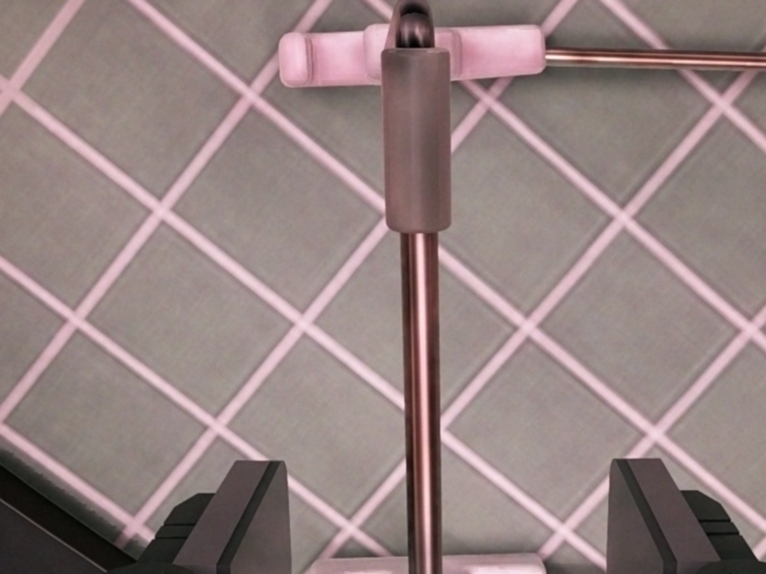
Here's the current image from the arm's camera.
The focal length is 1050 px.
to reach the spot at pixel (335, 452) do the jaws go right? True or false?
false

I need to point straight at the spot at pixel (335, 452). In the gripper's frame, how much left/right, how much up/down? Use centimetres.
3.3 centimetres left; 3.8 centimetres down

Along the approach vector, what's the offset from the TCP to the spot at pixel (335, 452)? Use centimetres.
roughly 13.9 centimetres

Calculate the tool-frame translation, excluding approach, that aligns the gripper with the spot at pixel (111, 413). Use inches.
3.7 inches left; 1.0 inches down

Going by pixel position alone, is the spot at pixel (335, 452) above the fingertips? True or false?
true

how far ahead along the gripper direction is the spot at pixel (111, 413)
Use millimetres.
roughly 139 millimetres

